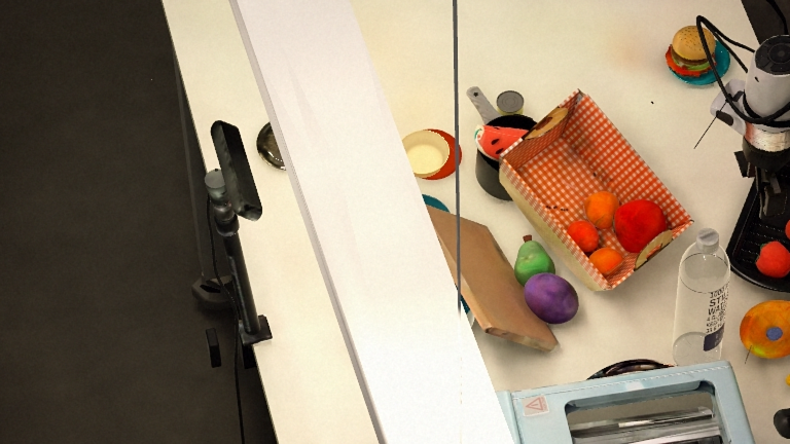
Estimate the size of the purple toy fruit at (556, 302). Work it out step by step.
Physical size ≈ 8.6 cm
Edges: (531, 277), (572, 318)
Size in the image = √((572 - 531)² + (318 - 277)²) = 58 px
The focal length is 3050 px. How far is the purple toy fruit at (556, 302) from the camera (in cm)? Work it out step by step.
Distance = focal length × physical size / size in the image = 3050 × 8.6 / 58 = 452.2 cm
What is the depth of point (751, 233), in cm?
463.5
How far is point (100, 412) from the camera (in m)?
5.39
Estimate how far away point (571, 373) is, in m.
4.49
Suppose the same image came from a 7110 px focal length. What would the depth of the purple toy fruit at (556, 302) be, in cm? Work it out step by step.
Distance = focal length × physical size / size in the image = 7110 × 8.6 / 58 = 1054.2 cm
